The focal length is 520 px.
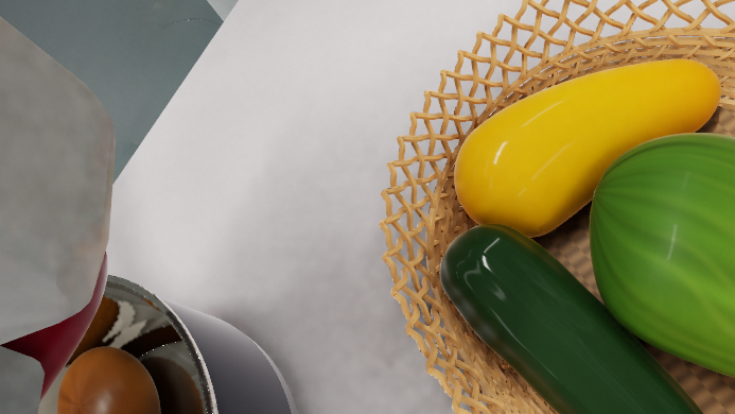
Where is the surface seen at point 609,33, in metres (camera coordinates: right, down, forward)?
(0.137, -0.098, 0.294)

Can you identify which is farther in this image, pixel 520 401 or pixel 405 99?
pixel 405 99

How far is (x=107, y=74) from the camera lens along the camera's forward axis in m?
1.662

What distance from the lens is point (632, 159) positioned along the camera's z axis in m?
0.209

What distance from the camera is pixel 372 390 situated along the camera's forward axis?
258mm

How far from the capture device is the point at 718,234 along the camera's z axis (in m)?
0.177

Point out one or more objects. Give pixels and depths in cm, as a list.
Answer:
- woven tan basket (445, 209): 25.7 cm
- dark green cucumber (637, 389): 18.6 cm

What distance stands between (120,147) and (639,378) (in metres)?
1.568

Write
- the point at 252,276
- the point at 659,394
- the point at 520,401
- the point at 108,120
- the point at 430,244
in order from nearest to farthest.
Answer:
1. the point at 108,120
2. the point at 659,394
3. the point at 520,401
4. the point at 430,244
5. the point at 252,276

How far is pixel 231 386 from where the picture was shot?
20.8 centimetres

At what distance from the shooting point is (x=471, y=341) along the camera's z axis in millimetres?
229

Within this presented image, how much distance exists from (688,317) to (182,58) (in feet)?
5.320

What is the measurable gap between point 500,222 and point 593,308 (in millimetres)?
53

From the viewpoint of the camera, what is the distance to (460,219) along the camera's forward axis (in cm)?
26.1

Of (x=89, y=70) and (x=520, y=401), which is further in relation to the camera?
(x=89, y=70)

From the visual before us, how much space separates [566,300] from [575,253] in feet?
0.180

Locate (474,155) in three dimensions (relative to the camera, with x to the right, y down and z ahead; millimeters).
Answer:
(47, -23, 230)

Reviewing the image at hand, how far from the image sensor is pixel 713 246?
17.6 centimetres
